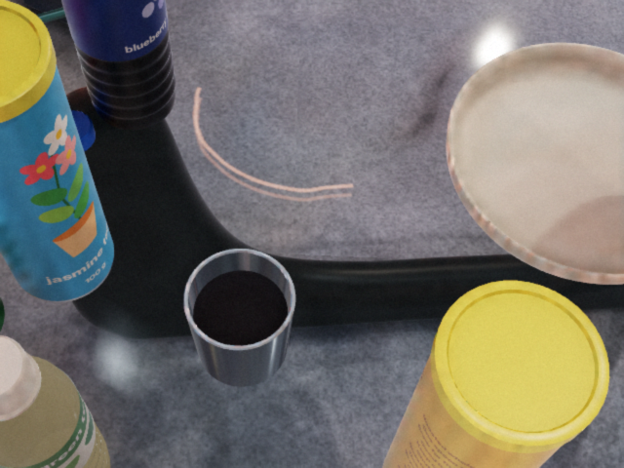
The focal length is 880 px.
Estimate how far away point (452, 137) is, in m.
0.622
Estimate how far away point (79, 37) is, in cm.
54.5
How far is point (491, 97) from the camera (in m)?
0.648
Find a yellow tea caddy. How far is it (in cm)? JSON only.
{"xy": [535, 363], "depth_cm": 34.1}
